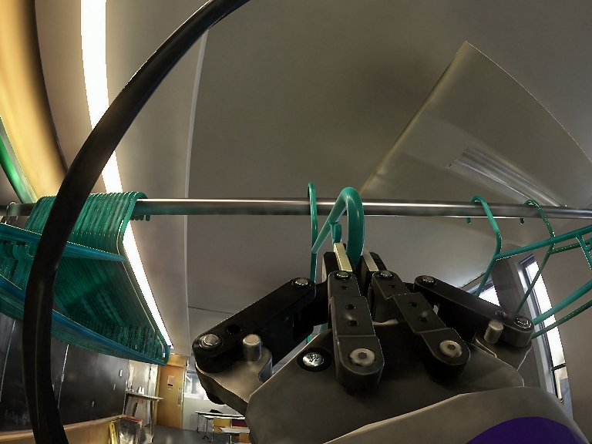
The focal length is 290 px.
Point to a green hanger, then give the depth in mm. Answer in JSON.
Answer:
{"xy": [354, 227], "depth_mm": 138}

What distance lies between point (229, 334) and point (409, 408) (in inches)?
2.26

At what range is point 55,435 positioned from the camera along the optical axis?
0.82 inches

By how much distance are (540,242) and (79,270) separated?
641 millimetres

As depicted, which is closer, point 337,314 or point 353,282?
point 337,314

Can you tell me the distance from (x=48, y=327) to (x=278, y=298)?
8.3 cm

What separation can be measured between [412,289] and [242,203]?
0.996 feet

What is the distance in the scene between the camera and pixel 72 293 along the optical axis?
0.387 m

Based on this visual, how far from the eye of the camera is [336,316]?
8.6 centimetres

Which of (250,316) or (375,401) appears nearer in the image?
(375,401)

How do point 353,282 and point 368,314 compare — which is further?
point 353,282

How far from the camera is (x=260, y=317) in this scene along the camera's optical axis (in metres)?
0.094

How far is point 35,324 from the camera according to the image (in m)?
0.027

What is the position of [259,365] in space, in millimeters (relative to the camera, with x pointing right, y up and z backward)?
(-11, -45, -81)

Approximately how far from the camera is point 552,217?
1.333 feet

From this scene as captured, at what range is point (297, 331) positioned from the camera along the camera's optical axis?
0.116 metres

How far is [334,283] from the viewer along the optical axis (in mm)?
115

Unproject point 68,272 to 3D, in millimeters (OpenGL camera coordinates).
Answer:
(-370, -82, -361)
